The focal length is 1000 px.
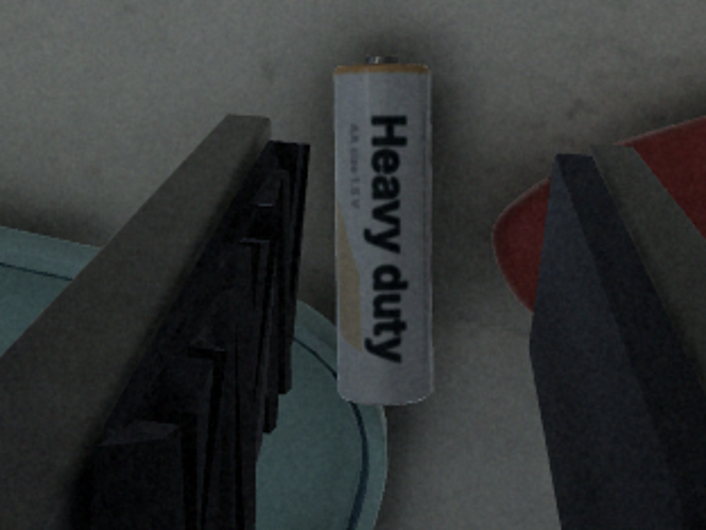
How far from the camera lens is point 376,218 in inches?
5.55

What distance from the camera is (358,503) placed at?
6.75 inches

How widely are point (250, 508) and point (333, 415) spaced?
10.4cm

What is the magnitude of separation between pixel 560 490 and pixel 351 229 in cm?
7.8

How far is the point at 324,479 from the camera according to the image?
17.4 cm

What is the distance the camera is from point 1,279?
0.534 feet

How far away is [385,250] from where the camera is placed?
14.2 cm

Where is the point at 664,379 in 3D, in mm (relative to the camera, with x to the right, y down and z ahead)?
(15, 6, 49)

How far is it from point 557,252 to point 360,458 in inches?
3.88

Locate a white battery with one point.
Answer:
[399, 279]

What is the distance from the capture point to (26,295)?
0.537ft

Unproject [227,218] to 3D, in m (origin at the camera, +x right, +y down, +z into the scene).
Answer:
(-0.008, -0.003, 0.066)

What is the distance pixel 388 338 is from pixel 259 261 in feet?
0.271

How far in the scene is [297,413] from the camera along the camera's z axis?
170 mm

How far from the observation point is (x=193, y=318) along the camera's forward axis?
52mm
